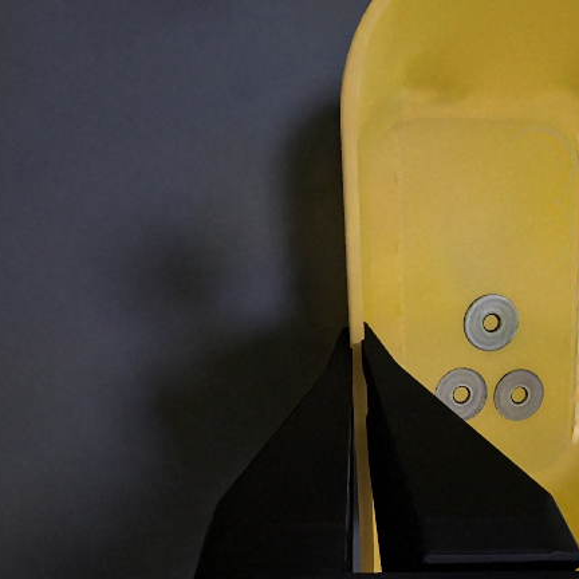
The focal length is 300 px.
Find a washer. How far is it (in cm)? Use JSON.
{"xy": [534, 397], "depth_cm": 17.3}
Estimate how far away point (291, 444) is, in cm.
5.4
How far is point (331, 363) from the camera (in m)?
0.08
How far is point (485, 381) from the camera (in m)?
0.17
